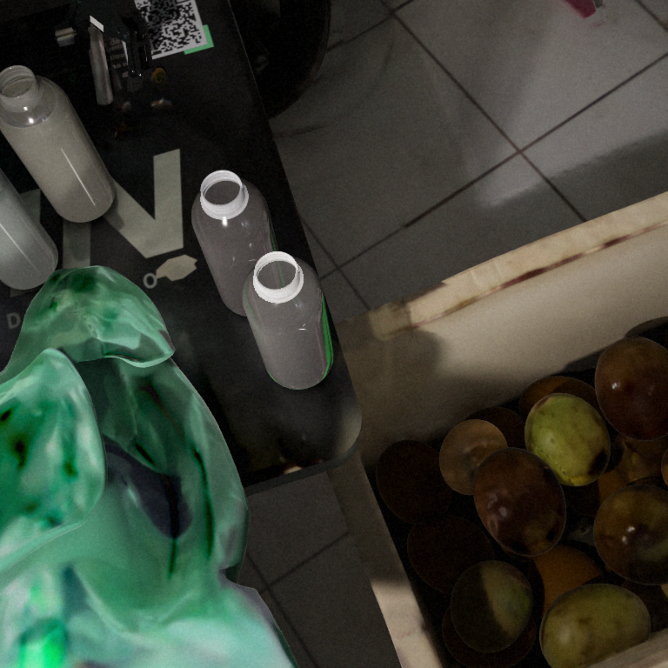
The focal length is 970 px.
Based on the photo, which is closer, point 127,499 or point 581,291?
point 127,499

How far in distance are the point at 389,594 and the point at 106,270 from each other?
505mm

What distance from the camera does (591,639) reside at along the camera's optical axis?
1190 mm

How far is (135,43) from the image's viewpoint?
0.957 meters

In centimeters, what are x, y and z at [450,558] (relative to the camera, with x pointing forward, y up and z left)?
(139.7, -32.4, -16.9)

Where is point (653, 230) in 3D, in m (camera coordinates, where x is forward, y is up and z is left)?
(1.210, 0.129, -0.399)

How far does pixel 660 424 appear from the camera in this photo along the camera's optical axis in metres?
1.302

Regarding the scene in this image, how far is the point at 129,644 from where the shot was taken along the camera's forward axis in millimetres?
643

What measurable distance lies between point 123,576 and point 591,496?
91.8 centimetres

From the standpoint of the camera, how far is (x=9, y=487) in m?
0.658

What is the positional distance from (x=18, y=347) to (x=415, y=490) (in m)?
0.805

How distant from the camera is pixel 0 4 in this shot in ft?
5.439

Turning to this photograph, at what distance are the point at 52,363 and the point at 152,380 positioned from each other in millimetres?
81

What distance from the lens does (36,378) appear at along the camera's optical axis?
68.1 centimetres

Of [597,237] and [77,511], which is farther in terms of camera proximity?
[597,237]

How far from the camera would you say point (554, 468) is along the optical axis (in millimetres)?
1318

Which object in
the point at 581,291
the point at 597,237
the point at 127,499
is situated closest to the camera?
the point at 127,499
